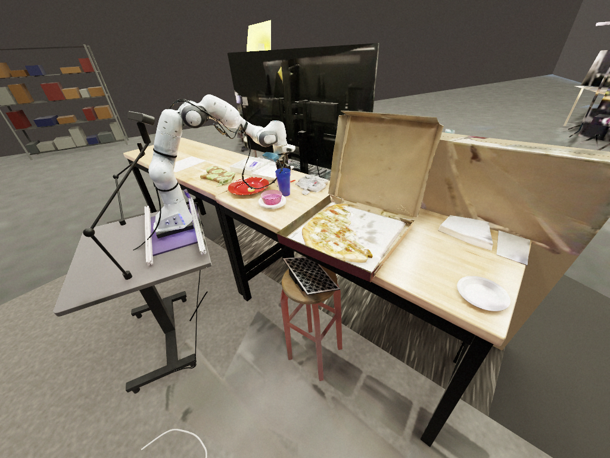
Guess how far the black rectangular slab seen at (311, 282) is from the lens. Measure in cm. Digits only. 134.2
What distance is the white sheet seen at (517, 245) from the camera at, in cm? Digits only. 108.9
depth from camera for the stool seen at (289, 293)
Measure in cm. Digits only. 135.3
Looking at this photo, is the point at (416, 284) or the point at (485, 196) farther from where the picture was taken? point at (485, 196)
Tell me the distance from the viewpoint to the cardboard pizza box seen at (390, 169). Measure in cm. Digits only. 127.9
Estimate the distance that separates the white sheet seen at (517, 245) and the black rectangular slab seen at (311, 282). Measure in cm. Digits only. 91.1
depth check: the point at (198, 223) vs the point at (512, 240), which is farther point at (198, 223)
